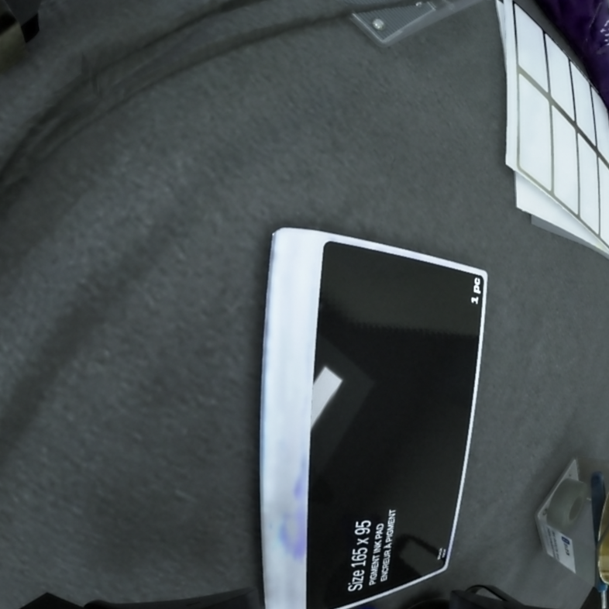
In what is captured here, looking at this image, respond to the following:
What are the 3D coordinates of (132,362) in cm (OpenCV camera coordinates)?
(-6.9, 2.1, 13.9)

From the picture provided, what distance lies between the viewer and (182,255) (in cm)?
14.7

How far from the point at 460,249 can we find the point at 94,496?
22.8cm

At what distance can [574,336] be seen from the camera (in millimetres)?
270

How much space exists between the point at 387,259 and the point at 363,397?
63 mm

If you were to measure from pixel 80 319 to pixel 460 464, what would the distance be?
20.4 centimetres

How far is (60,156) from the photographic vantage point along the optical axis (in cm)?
12.4

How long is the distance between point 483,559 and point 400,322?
8.75 inches

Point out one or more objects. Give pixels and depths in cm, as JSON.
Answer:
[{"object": "white label sheets", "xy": [572, 124], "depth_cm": 26.9}, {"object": "purple umbrella", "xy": [576, 15], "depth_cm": 24.2}, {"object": "clear case", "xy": [569, 540], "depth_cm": 20.8}, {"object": "flat rectangular box", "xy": [353, 467], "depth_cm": 15.7}]

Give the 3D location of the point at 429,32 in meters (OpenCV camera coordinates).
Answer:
(0.074, -0.190, 0.201)

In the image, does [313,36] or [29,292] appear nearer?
[29,292]

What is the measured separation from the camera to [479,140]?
21.7cm

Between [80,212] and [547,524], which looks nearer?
[80,212]

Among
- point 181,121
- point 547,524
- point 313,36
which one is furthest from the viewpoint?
point 547,524

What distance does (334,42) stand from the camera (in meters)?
0.173

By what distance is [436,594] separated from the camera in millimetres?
206

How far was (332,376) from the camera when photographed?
0.154 meters

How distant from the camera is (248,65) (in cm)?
15.4
